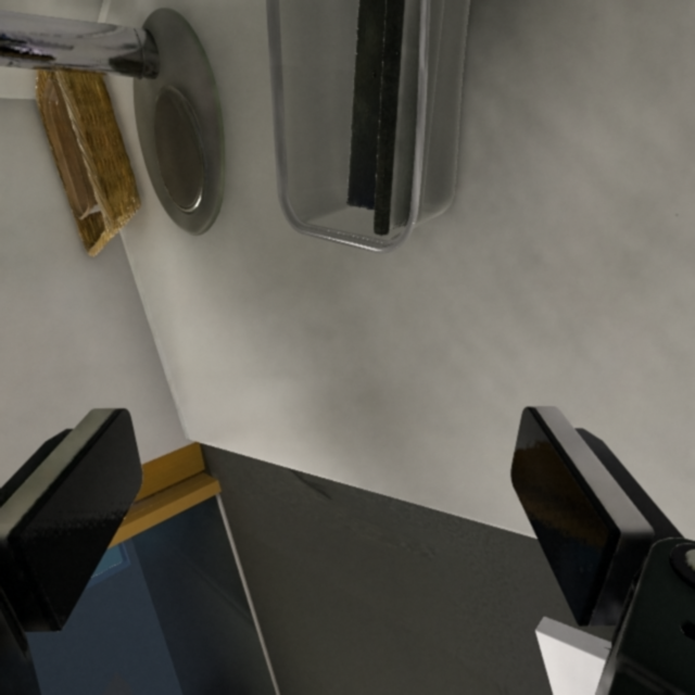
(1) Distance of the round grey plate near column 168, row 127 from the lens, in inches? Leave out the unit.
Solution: 19.4
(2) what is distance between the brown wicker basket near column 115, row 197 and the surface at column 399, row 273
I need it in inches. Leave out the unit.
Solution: 18.7
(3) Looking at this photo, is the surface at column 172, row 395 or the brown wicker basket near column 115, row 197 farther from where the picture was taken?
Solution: surface at column 172, row 395
